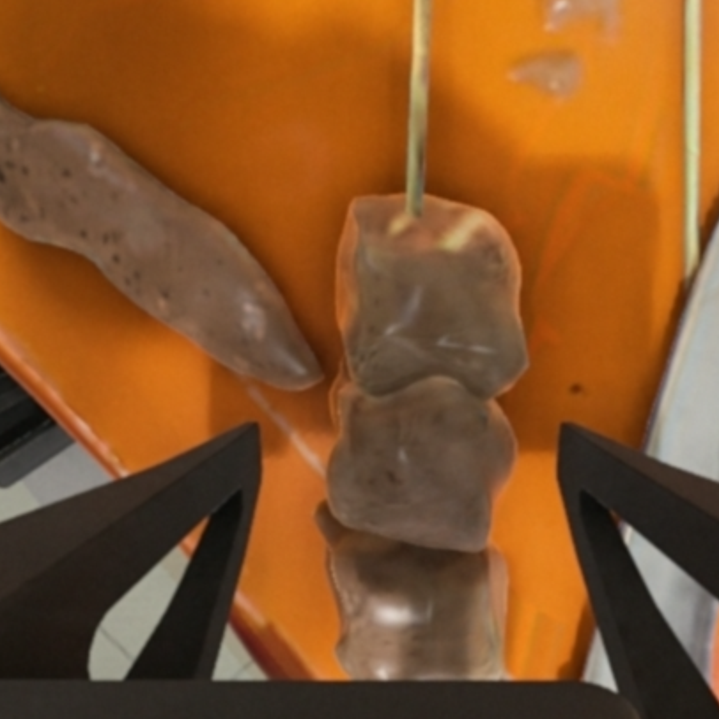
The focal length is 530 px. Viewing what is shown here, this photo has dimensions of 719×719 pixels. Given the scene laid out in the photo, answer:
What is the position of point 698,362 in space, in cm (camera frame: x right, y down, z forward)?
(8.7, -0.1, 13.2)

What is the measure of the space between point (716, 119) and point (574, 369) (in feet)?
0.242

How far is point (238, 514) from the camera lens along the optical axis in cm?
11.4

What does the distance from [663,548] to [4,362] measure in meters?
0.158

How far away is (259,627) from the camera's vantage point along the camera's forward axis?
17.3 cm

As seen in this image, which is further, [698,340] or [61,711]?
[698,340]

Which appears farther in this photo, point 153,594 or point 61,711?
point 153,594

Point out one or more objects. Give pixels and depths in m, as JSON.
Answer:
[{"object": "kitchen knife", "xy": [718, 363], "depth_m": 0.132}, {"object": "meat skewer", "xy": [425, 560], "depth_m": 0.123}]

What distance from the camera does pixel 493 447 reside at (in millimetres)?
118

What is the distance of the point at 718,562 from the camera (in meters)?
0.066

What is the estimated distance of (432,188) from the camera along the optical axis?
0.427 ft

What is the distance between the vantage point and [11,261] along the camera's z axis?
0.476ft

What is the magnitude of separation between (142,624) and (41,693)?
117.0 centimetres

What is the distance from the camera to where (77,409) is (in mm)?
157

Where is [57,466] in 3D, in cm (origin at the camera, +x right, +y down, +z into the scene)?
(-38.9, 11.9, 78.5)

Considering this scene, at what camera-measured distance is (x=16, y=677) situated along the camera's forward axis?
0.056 metres

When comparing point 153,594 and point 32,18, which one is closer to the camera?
point 32,18

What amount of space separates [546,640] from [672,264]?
0.363 ft
